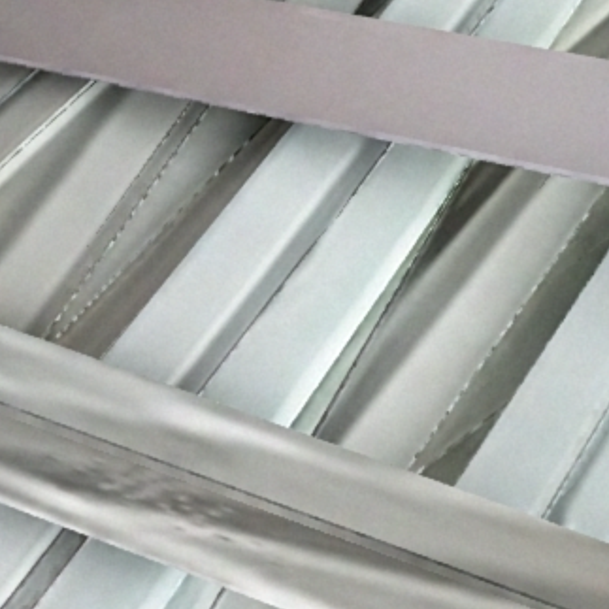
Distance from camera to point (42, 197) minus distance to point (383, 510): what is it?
Something like 0.077 meters.
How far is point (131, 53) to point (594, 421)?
0.121 meters or so.
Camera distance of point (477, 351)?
0.339 meters.
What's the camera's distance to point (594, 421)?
Approximately 0.323 meters.
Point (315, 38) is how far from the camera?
It's about 0.354 meters away.
